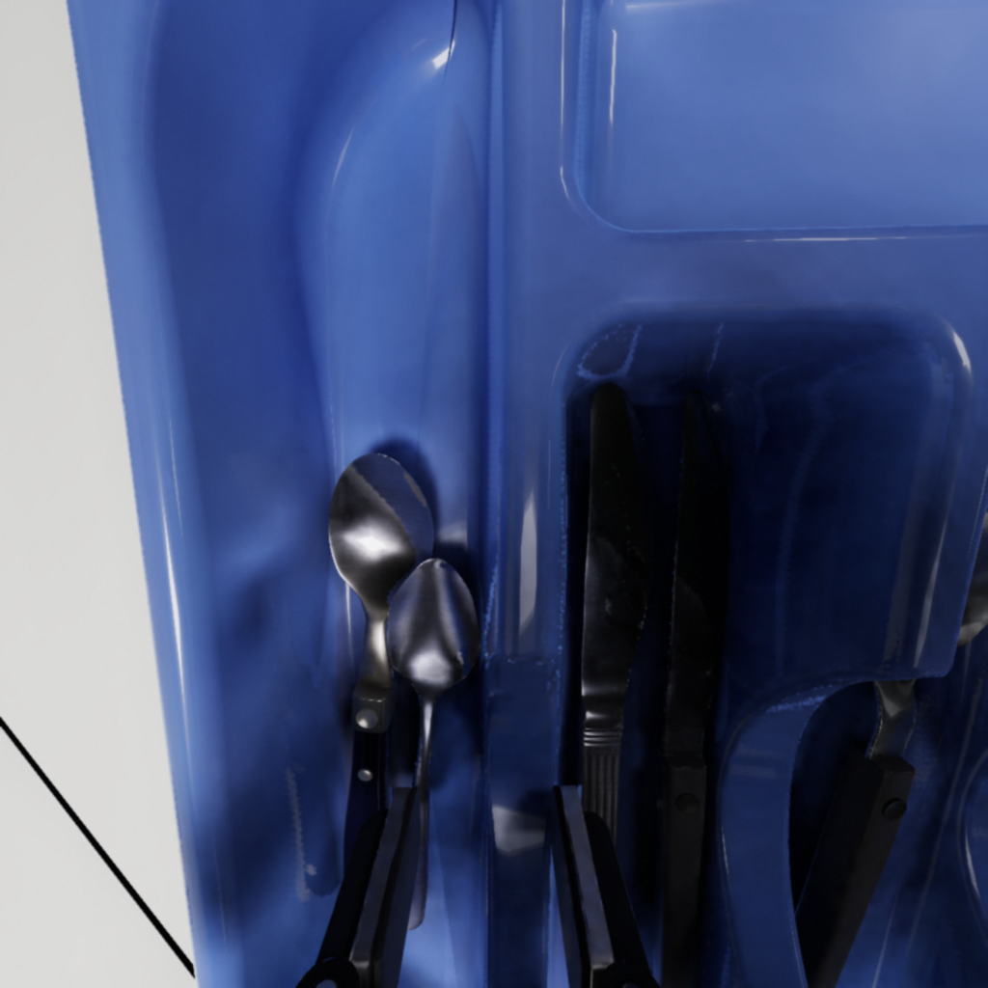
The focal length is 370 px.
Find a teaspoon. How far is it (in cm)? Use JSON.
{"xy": [379, 498], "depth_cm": 10.4}
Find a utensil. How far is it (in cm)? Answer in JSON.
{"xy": [845, 843], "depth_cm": 10.3}
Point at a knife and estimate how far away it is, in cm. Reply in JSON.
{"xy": [616, 617], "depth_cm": 10.4}
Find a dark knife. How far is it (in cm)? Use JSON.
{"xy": [694, 615], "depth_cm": 10.5}
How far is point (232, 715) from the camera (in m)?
0.079
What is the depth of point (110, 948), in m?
0.147
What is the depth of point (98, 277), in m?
0.109
